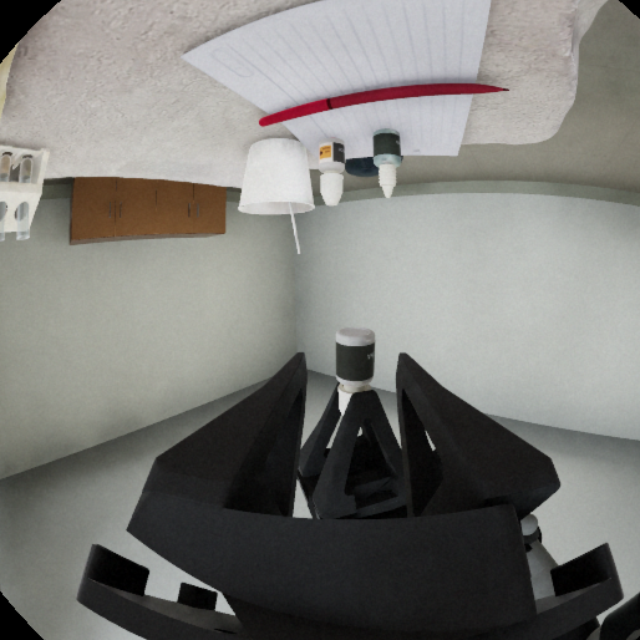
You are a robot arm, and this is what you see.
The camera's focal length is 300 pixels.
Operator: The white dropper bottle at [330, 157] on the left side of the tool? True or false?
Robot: True
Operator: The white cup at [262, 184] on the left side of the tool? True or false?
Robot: True
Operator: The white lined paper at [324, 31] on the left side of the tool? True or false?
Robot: True
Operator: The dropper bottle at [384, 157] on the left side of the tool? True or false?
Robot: False
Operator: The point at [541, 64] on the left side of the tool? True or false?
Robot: False
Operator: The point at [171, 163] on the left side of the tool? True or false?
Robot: True
